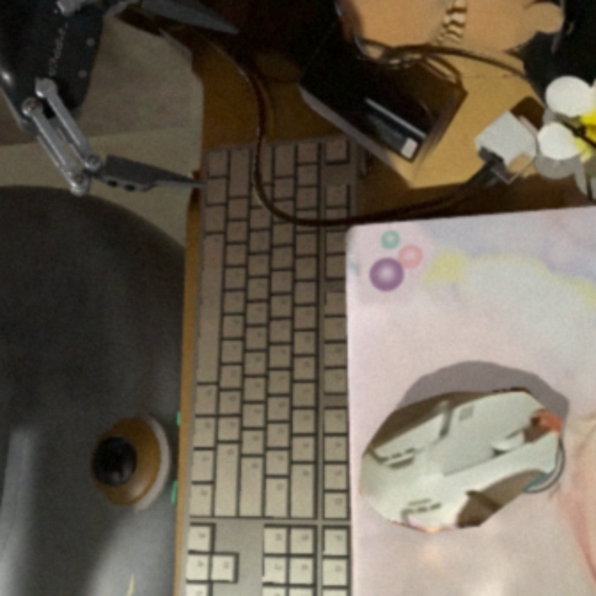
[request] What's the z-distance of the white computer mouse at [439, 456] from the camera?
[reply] Looks like 42.0 cm.
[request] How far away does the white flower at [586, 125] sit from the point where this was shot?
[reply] Somewhere near 48.6 cm.
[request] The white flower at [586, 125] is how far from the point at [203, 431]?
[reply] 36.5 cm or so.
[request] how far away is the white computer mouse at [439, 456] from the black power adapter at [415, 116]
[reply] Approximately 25.6 cm.
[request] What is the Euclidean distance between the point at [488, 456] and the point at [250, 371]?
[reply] roughly 19.5 cm
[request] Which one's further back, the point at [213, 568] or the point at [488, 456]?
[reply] The point at [213, 568] is farther.
